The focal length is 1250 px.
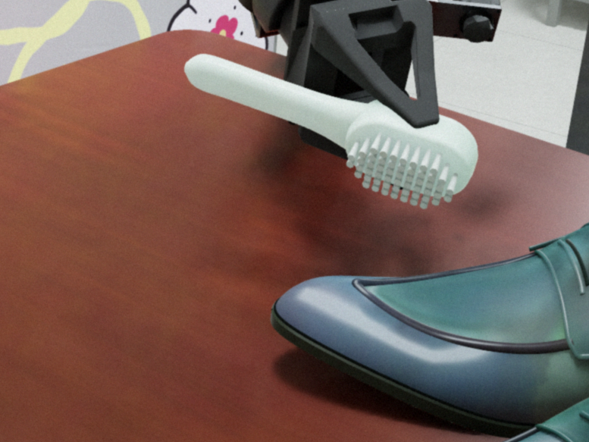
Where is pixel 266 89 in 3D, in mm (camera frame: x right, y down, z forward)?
(-15, -70, 667)

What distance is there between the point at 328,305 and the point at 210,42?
1.689ft

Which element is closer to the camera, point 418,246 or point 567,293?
point 567,293

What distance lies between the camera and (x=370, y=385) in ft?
2.021

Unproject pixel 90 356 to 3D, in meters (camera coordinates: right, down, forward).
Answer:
(-0.106, 0.071, 0.652)

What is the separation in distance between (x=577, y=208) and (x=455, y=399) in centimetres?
28.0

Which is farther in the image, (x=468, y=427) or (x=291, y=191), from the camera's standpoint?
(x=291, y=191)

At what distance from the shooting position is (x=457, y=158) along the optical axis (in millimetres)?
643

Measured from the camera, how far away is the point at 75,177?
83.7 cm

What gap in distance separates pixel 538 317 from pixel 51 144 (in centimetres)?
40.6

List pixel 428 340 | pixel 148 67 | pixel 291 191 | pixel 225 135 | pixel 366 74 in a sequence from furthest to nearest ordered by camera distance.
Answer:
pixel 148 67 > pixel 225 135 > pixel 291 191 > pixel 366 74 > pixel 428 340

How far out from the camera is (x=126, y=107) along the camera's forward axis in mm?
949

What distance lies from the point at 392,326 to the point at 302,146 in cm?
31.3

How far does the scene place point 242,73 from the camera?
669 millimetres

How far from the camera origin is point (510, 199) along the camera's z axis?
85.3 cm

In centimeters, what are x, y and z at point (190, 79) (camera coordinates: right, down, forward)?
(-5.7, -7.7, 68.2)

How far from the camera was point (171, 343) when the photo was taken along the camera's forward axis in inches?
26.31

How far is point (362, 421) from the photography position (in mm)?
619

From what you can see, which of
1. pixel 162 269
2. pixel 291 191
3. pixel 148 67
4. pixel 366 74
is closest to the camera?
pixel 366 74

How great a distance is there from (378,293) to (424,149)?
7.8 cm

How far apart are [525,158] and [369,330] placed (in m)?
0.343

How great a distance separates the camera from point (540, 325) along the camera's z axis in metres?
0.612

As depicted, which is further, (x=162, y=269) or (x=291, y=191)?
(x=291, y=191)
